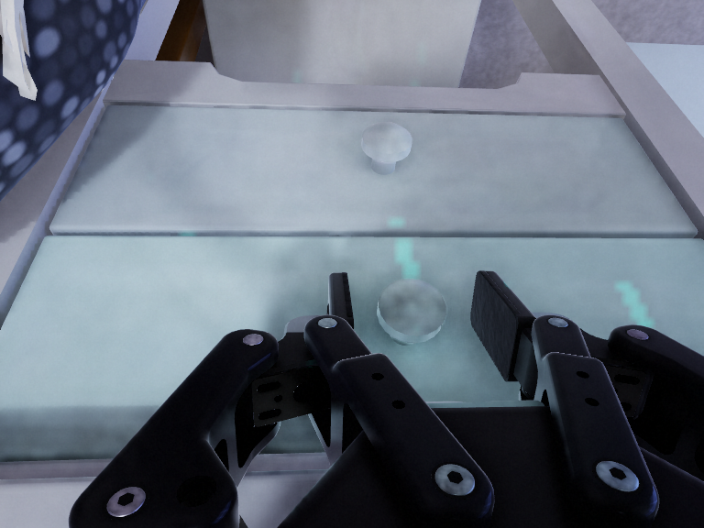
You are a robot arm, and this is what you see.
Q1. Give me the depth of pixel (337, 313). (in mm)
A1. Estimated at 132mm.

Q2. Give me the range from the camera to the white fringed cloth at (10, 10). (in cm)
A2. 13.2cm, roughly.

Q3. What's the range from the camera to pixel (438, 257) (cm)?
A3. Somewhere near 20.2cm.

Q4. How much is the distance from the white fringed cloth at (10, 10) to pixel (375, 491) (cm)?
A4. Somewhere around 15.8cm.

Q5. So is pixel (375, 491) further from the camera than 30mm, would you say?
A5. Yes

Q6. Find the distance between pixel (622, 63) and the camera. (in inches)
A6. Close to 12.2in.

